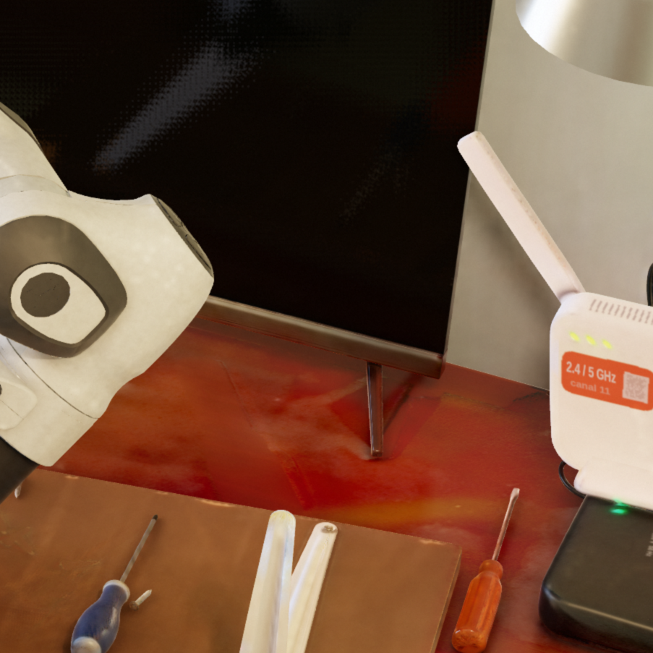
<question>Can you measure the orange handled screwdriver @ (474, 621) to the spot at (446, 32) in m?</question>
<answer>Straight line: 0.41 m.</answer>
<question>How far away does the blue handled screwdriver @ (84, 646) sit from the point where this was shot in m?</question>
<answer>Looks like 2.45 m.</answer>
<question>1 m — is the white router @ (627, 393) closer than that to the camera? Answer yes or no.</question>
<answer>No</answer>
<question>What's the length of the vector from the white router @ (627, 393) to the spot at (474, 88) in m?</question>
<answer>Best guess: 0.24 m.</answer>
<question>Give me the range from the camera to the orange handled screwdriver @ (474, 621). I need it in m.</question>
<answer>Depth: 2.54 m.</answer>
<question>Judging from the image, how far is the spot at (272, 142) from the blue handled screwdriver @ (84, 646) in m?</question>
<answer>Estimated: 0.43 m.</answer>
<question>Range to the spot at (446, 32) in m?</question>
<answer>Close to 2.59 m.</answer>
